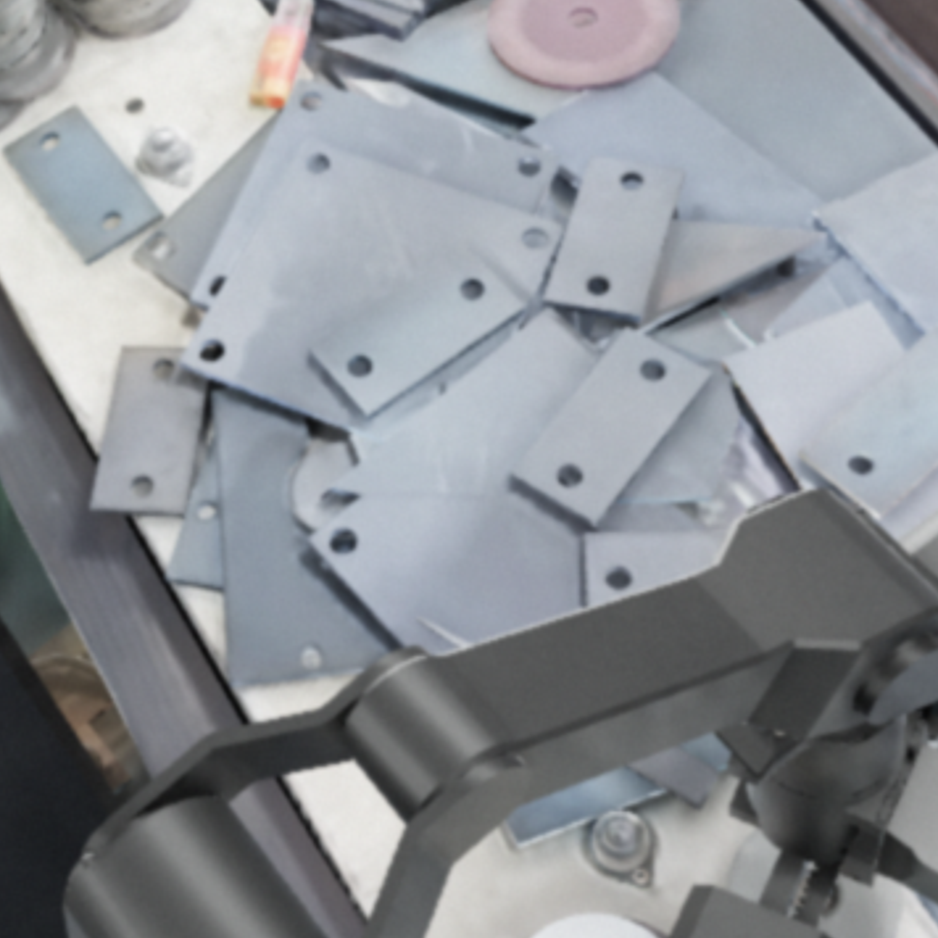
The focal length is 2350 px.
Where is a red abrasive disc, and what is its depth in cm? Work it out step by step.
Position in the image: (536, 56)
Opposite edges: (488, 21), (679, 21)
Apparent size = 679 - 488 = 191 px
Real size ≈ 10.5 cm
Distance from the camera = focal length · real size / apparent size = 2350 · 10.5 / 191 = 129.2 cm
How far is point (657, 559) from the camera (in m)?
1.091
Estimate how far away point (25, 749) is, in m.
1.525
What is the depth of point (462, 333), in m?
1.171
